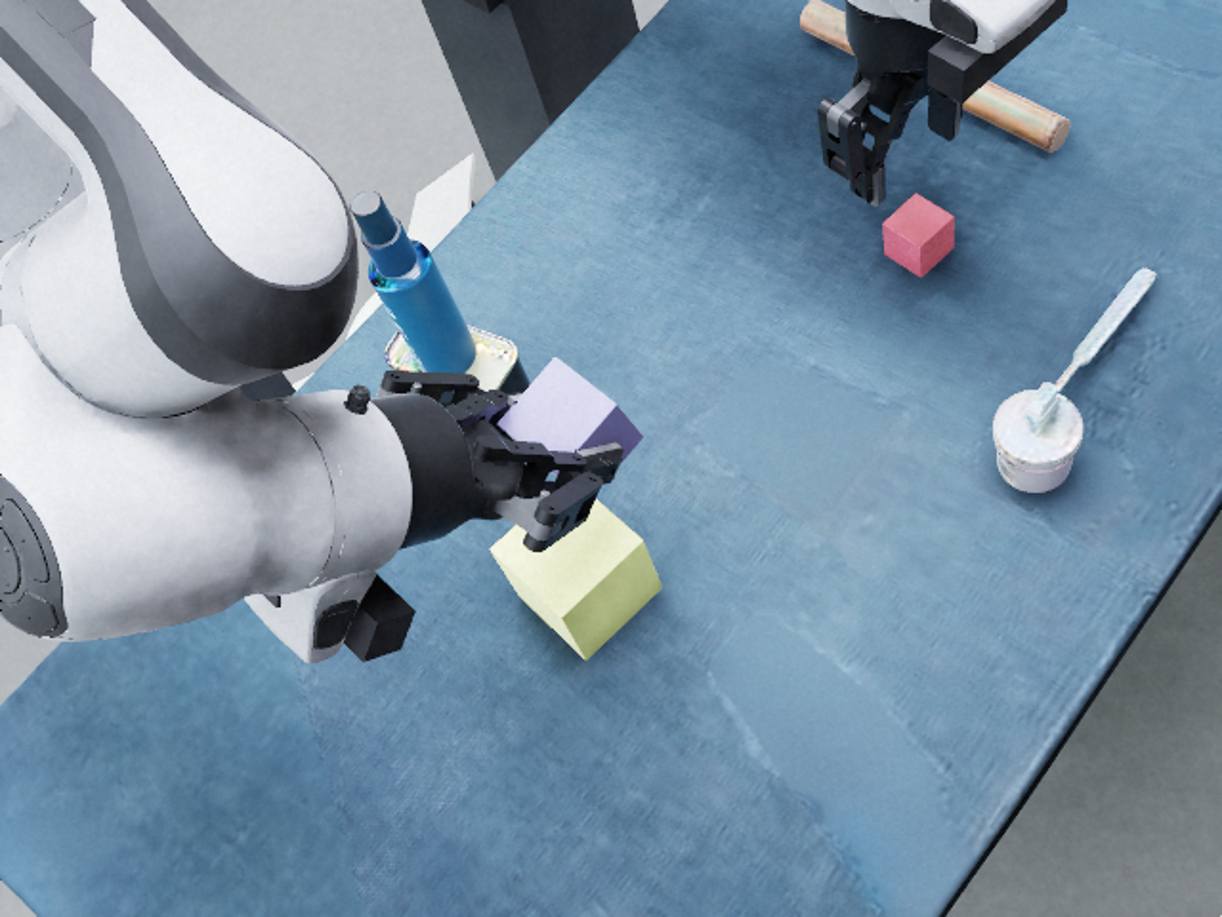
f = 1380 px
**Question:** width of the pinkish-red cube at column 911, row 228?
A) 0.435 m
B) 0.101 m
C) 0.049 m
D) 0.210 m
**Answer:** C)

